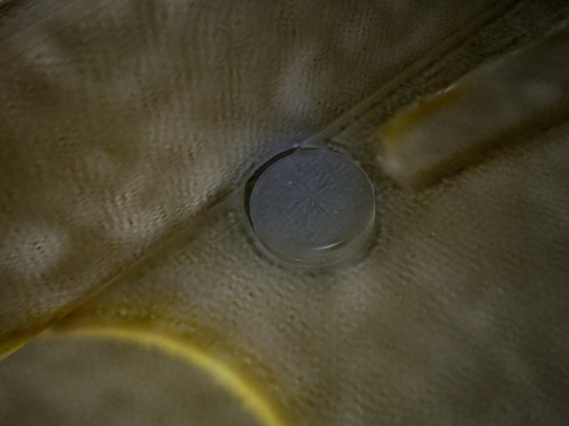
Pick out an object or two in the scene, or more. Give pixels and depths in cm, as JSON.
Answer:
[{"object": "dark grey bottle cap", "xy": [329, 211], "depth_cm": 14.3}]

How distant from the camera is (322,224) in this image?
141mm

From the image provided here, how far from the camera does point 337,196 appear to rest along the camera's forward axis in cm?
14.5

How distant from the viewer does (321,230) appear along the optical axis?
140 millimetres

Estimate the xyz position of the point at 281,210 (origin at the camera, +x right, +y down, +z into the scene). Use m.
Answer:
(-0.001, -0.001, 0.145)

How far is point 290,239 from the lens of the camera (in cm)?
14.0

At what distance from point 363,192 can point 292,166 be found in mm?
20

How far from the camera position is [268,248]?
146 millimetres

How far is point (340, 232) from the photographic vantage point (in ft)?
0.457

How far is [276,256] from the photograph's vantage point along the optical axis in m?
0.146

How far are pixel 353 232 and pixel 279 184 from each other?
0.023 metres

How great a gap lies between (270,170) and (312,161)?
11 millimetres

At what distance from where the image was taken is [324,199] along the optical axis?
0.476ft

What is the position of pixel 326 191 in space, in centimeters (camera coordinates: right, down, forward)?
(1.0, -0.5, 14.6)
